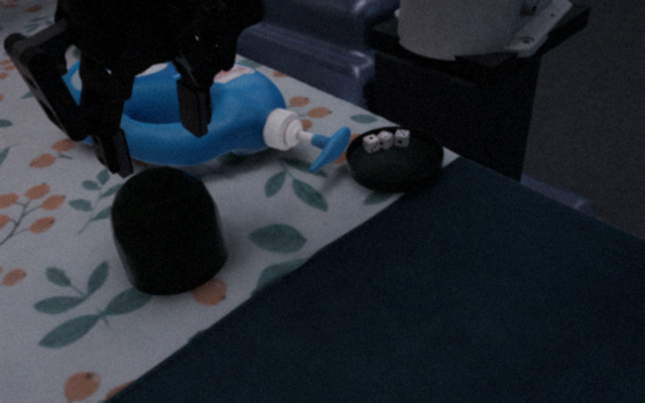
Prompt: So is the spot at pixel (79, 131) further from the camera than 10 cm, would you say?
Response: yep

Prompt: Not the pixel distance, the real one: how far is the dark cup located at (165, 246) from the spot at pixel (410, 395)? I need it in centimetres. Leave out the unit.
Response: 18.1

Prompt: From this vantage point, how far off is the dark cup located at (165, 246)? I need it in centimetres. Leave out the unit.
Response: 38.1

